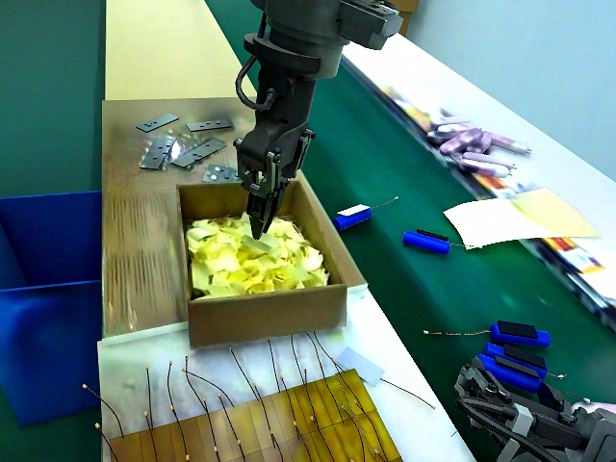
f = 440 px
Can you tell how far the flat brown board at column 145, row 296 is from the camera, in inches?

19.0

Can you tell how far the surface at column 110, row 82 is from the camera, in inches?

36.2

Can you tell how far the pale yellow sheet at column 508, row 218 is from the camera, in inches?

27.9

Can you tell how far the surface at column 370, row 251 is from the camera, in inches?

25.2

Can you tell how far the surface at column 433, row 455 is from the camera, in inches?

15.7

Can you tell how far the brown cardboard box at column 314, row 305 is from the camera, in inches?

17.7

Compare the surface at column 458, row 161 with the surface at column 192, row 234: which one is closer to the camera?

surface at column 192, row 234

What is the depth value of the surface at column 119, row 42, in inches?

43.4

